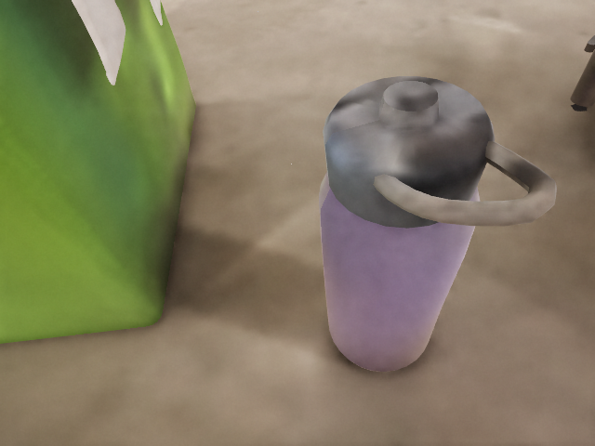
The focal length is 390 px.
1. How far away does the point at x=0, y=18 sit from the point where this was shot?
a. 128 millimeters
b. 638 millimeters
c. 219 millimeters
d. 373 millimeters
c
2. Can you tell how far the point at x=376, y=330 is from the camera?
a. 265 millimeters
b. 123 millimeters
a
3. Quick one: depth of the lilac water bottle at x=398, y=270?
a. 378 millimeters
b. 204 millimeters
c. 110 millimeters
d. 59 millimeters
b
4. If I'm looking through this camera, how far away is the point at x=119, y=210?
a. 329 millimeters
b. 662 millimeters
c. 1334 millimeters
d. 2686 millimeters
a
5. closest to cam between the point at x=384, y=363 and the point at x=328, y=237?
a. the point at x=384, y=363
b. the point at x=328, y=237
b
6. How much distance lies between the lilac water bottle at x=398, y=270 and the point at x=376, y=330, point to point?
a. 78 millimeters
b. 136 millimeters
a
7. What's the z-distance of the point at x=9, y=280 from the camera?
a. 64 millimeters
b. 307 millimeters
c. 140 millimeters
b
